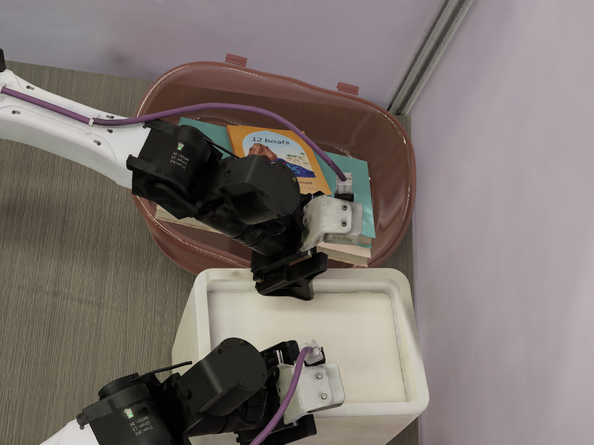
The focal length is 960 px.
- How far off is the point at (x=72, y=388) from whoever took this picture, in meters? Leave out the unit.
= 1.32
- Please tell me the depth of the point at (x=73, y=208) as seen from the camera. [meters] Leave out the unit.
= 1.44
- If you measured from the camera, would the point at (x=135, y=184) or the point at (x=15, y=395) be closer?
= point at (x=135, y=184)
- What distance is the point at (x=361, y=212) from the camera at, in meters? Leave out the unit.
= 1.04
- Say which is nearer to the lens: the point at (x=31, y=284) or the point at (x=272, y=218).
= point at (x=272, y=218)
